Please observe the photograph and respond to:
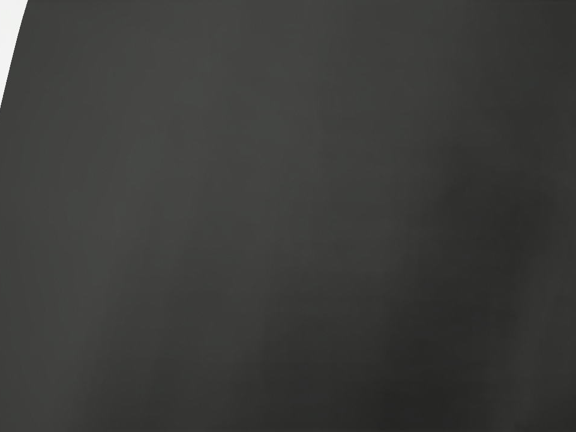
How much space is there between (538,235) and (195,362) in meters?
0.07

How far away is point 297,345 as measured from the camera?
0.399 ft

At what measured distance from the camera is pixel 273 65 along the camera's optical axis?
0.418 feet

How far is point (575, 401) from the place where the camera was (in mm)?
111

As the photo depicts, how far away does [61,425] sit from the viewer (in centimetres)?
11.8

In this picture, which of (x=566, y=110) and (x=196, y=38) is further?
(x=196, y=38)

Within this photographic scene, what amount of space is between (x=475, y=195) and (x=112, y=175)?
0.07m

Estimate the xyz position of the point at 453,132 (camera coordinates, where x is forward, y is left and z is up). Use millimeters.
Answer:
(115, -32, 16)

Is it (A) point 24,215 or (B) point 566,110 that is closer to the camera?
(B) point 566,110

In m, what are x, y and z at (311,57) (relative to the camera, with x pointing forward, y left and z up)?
(0.125, -0.005, 0.033)

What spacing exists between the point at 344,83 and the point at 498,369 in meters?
0.06

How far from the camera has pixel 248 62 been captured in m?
0.13

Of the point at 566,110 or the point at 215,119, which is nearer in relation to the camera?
the point at 566,110

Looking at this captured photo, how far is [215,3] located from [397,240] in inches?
2.51

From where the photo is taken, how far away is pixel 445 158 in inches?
4.57

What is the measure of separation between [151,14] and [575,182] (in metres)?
0.09

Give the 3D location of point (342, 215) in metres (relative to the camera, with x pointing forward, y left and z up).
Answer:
(0.123, -0.011, 0.000)

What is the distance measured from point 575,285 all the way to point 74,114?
0.11 metres

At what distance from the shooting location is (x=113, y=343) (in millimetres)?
122

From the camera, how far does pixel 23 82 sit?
136 mm

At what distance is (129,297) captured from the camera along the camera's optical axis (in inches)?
4.86
